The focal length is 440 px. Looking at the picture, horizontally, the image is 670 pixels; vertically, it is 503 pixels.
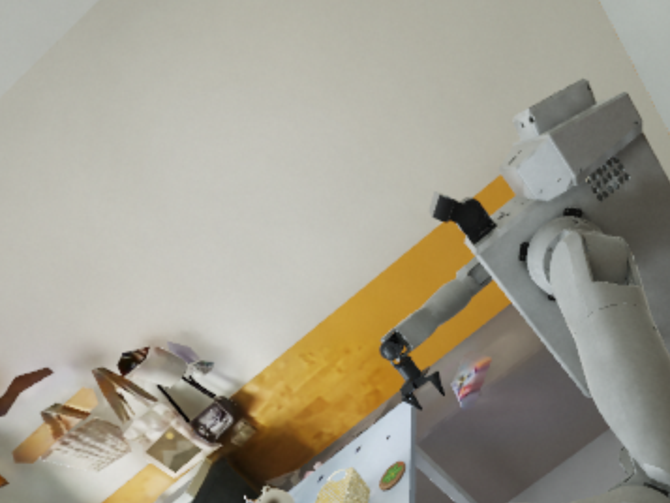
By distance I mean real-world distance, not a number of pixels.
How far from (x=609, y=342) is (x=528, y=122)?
470 millimetres

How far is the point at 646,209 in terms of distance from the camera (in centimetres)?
73.0

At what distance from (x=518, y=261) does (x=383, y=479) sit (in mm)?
804

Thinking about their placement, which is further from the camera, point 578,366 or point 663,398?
point 578,366

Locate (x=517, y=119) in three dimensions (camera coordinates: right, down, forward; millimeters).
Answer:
(355, -269, 852)

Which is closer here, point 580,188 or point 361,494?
point 580,188

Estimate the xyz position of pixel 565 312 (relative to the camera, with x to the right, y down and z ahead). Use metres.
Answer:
(0.346, 0.087, 0.602)

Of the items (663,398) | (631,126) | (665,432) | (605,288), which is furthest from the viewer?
(631,126)

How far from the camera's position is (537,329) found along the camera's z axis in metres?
0.804

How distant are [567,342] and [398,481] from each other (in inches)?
25.81

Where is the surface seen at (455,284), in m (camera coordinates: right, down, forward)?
(0.386, 0.100, 1.410)

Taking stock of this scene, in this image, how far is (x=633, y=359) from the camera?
44.3 centimetres

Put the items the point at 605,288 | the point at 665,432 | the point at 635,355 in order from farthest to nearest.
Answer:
the point at 605,288, the point at 635,355, the point at 665,432

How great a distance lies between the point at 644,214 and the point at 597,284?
1.016ft

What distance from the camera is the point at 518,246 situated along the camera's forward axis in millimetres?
783

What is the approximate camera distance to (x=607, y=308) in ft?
1.693

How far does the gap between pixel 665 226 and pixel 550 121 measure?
1.004 ft

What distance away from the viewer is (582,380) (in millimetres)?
806

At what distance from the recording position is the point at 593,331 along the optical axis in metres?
0.511

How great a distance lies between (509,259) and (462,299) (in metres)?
0.620

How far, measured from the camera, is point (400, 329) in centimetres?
134.8

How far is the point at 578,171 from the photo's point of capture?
0.706 metres

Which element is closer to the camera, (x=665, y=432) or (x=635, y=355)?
(x=665, y=432)
